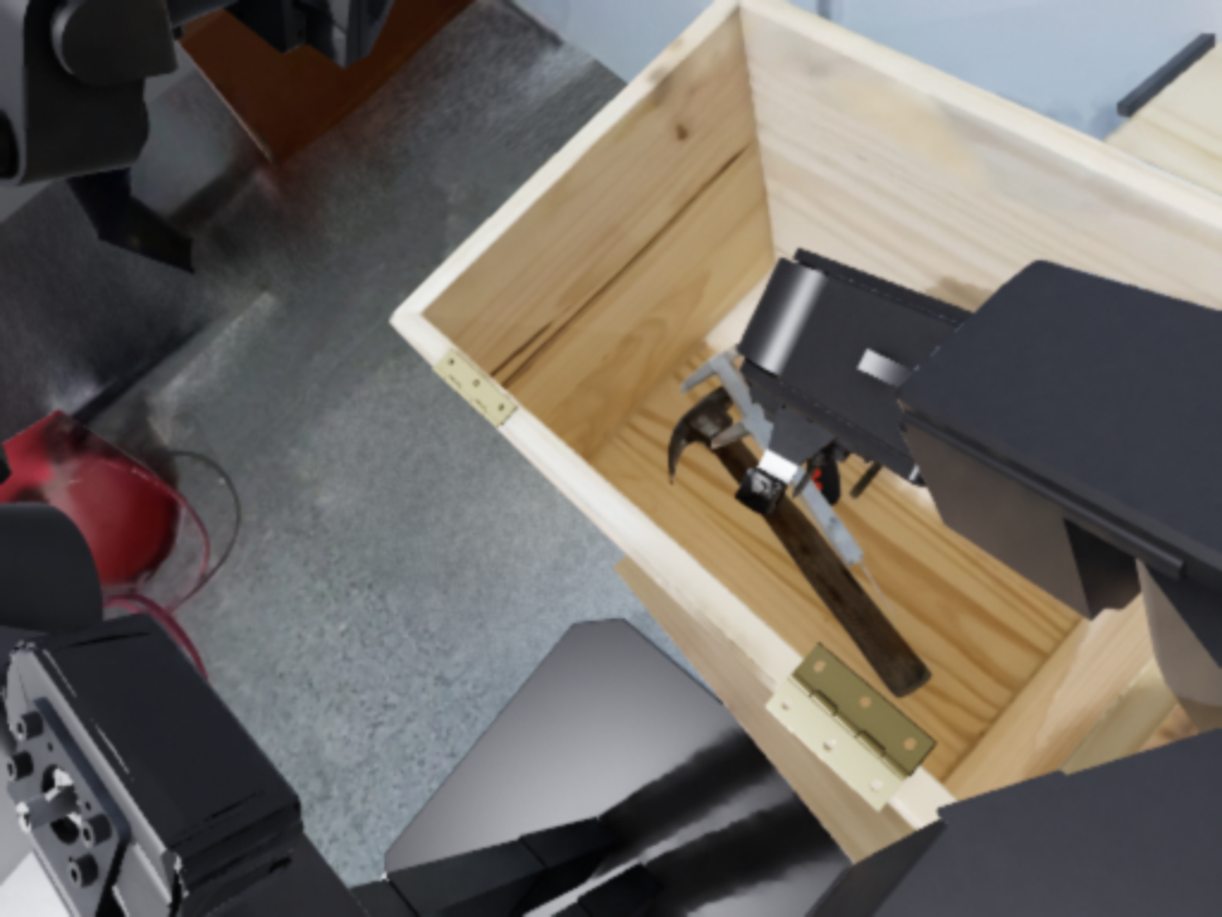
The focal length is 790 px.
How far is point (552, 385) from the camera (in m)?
0.673
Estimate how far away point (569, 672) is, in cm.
133.3
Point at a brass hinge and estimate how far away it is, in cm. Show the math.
Pixel: (853, 727)
Opposite edges: (821, 757), (879, 692)
Size in pixels = √((879 − 821)² + (757 − 692)²) = 87 px
Physical size ≈ 4.0 cm
Depth = focal length × physical size / size in pixels = 790 × 4.0 / 87 = 36.3 cm
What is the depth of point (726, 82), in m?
0.583
